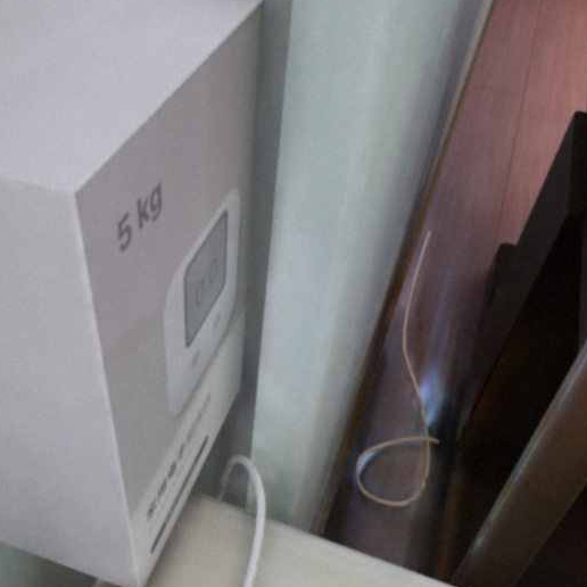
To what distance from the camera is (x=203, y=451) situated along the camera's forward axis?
0.888 ft

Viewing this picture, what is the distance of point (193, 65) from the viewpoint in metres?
0.161

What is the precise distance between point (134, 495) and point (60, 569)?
199 mm

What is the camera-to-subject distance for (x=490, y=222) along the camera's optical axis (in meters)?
1.233

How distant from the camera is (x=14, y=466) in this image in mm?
196

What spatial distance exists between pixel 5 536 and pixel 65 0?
0.609ft

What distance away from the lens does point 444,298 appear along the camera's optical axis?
106.2cm

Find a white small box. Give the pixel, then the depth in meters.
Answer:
(50, 381), 0.159 meters

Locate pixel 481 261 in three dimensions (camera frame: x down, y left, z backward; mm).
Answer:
(-48, -314, -1144)

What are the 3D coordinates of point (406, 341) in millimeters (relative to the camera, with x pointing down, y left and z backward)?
(77, -164, -980)

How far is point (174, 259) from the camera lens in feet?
0.586

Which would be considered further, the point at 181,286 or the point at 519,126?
the point at 519,126

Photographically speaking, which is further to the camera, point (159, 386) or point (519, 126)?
point (519, 126)

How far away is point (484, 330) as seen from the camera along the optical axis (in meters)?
0.843

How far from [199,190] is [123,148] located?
52 millimetres

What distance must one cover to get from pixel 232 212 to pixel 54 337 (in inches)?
3.56

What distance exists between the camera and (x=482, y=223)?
122.8 centimetres
